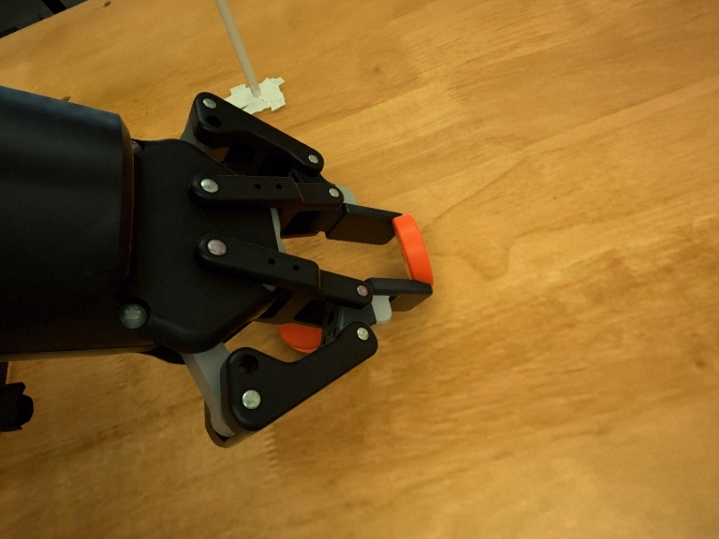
> Camera-to-pixel (652,152) range?
21.9 centimetres
> Which of these is closer to the viewer: pixel (6,140) or pixel (297,501)?
Pixel (6,140)
> Report the depth value at pixel (673,200).
20.6 centimetres
> Is pixel (663,514) more than 8 centimetres from where the picture was taken? (Y/N)
Y
> Is pixel (302,487) further away from the camera than pixel (245,189)? (Y/N)
Y
> dist pixel (245,189) to pixel (297,501)?
14.2 centimetres
